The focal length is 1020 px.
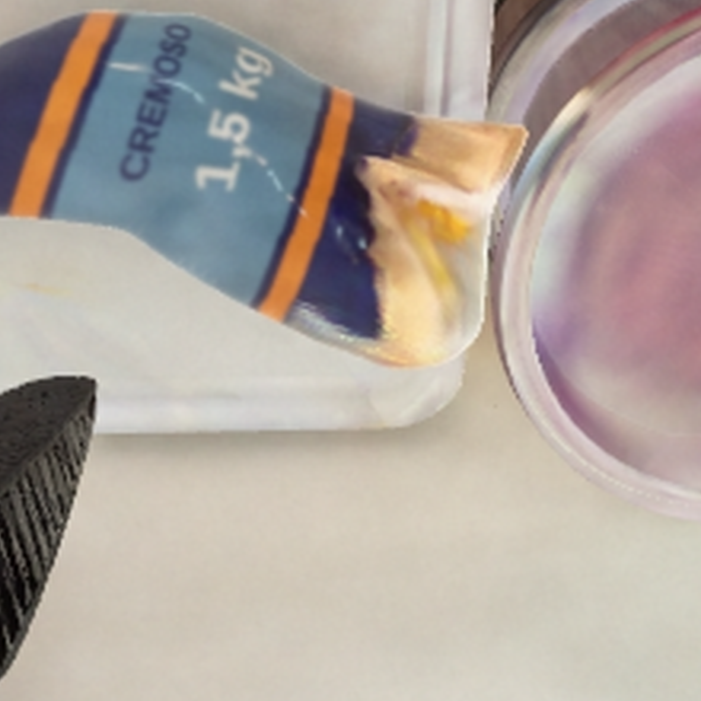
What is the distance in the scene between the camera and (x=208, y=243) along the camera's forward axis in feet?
0.762

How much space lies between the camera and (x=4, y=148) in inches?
9.13

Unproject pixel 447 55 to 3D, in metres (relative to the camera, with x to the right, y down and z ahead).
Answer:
(0.026, -0.079, 0.267)

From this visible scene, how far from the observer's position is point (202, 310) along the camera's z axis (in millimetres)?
308

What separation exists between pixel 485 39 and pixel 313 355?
0.109m

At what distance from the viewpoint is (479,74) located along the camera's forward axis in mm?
269

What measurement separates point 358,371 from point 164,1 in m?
0.123

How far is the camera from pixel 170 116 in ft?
0.746

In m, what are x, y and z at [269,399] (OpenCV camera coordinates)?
(-0.023, 0.013, 0.328)

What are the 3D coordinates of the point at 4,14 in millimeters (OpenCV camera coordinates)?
(-85, -85, 260)

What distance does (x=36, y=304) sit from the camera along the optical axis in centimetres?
30.6

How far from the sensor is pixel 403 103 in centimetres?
27.2

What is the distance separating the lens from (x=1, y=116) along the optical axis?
0.228 meters

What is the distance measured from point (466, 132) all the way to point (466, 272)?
36mm

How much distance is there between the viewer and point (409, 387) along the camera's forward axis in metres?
0.326
